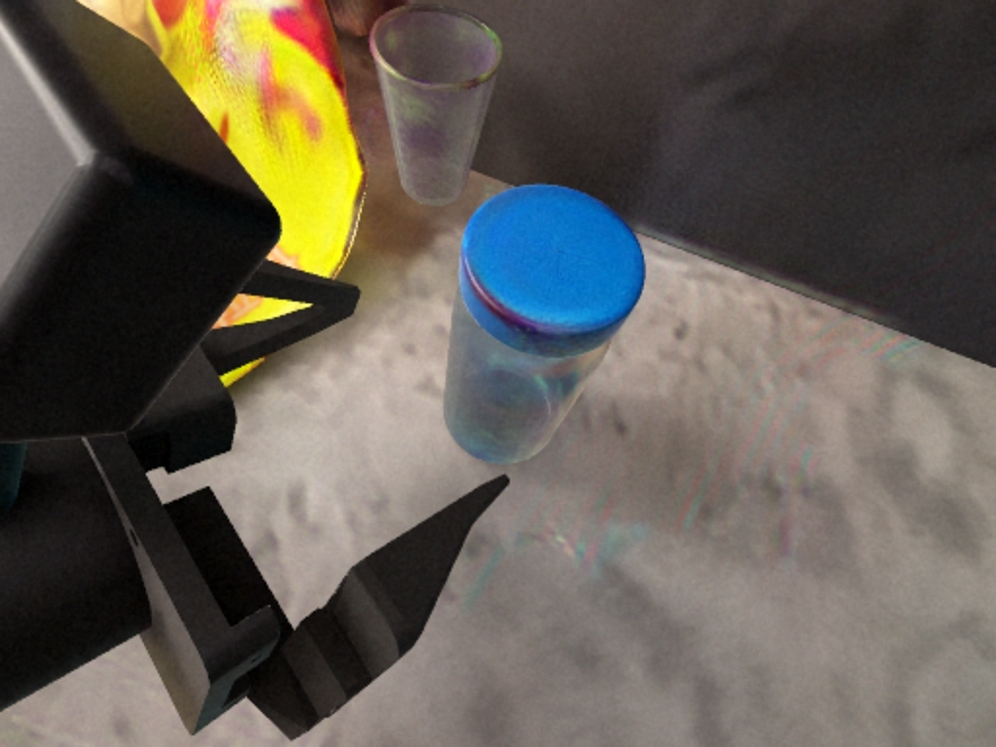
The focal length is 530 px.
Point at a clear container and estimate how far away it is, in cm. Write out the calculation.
Position in the image: (425, 107)
Edge pixels: (385, 114), (493, 89)
Size in pixels = √((493 − 385)² + (114 − 89)²) = 111 px
Physical size ≈ 5.9 cm
Depth = focal length × physical size ÷ size in pixels = 530 × 5.9 ÷ 111 = 28.2 cm
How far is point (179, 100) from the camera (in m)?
0.067
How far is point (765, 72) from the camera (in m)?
0.264
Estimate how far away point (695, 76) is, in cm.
27.5
